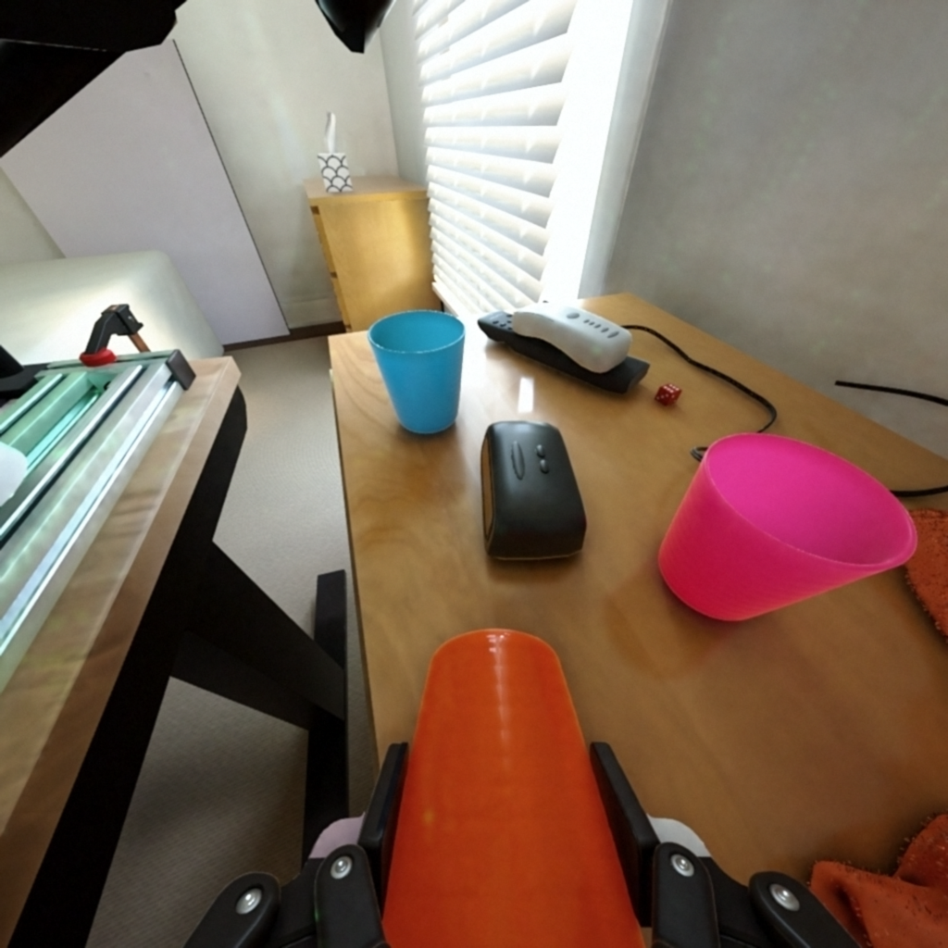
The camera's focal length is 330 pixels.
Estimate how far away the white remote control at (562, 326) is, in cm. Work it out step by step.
Real size ≈ 12.2 cm
Edge pixels: (524, 307), (624, 358)
Size in pixels = sqrt((624 - 524)^2 + (358 - 307)^2) = 112 px
Distance from the camera = focal length * real size / size in pixels = 330 * 12.2 / 112 = 35.9 cm
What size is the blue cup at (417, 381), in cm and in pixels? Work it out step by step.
Real size ≈ 10.3 cm
Edge pixels: (417, 311), (417, 432)
Size in pixels = 432 - 311 = 121 px
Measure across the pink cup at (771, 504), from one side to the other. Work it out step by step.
Real size ≈ 8.0 cm
Edge pixels: (746, 433), (805, 598)
Size in pixels = sqrt((805 - 746)^2 + (598 - 433)^2) = 175 px
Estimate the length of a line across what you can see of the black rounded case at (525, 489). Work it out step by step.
Real size ≈ 6.7 cm
Edge pixels: (481, 491), (578, 487)
Size in pixels = sqrt((578 - 481)^2 + (491 - 487)^2) = 97 px
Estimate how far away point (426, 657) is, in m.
0.179
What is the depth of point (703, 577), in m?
0.169
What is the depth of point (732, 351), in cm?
41.2
